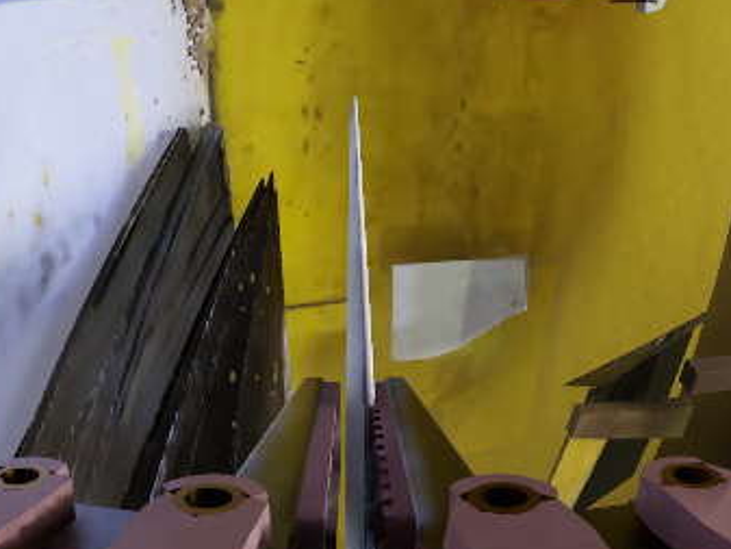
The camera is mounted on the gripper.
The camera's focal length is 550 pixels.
Is the spot at pixel column 714, row 372 nearer the camera than the stained baking tray at column 244, row 439 is? (Y/N)
Answer: N
Is the spot at pixel column 224, row 482 nearer the camera than the spot at pixel column 176, row 320 is? (Y/N)
Answer: Y
Is the spot at pixel column 233, row 398 nearer the camera than the spot at pixel column 287, row 432 is? (Y/N)
Answer: N
